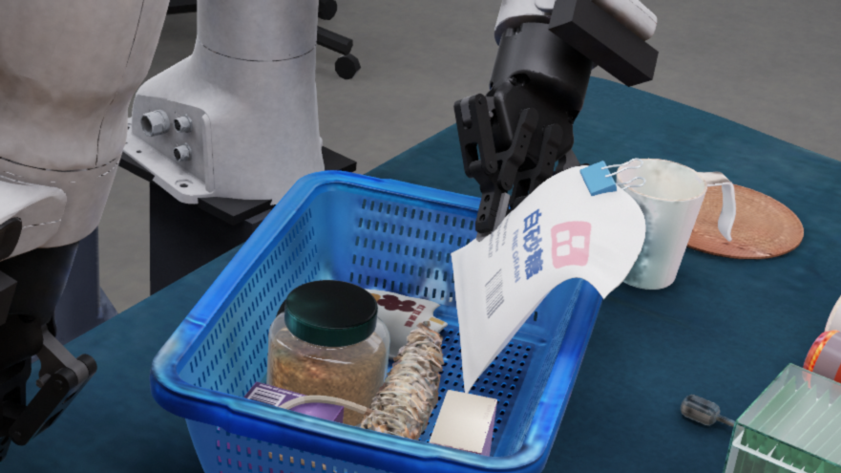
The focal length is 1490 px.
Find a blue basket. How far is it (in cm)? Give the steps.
Location: (186, 364)
Edge pixels: (196, 303), (570, 395)
Size in the image = sqrt((570 - 196)**2 + (395 - 303)**2) = 385 px
Physical size ~ 27.6 cm
Depth = focal length * physical size / size in the image = 1490 * 27.6 / 385 = 106.8 cm
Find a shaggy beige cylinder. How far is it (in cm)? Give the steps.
Location: (415, 394)
Edge pixels: (389, 371), (438, 396)
Size in the image = sqrt((438 - 389)**2 + (396 - 371)**2) = 55 px
Physical size ~ 4.1 cm
Depth = focal length * physical size / size in the image = 1490 * 4.1 / 55 = 111.1 cm
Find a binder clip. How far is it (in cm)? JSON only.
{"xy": [600, 174], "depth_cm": 106.4}
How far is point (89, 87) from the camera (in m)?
0.667
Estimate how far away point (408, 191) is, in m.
1.251
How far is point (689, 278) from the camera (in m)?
1.384
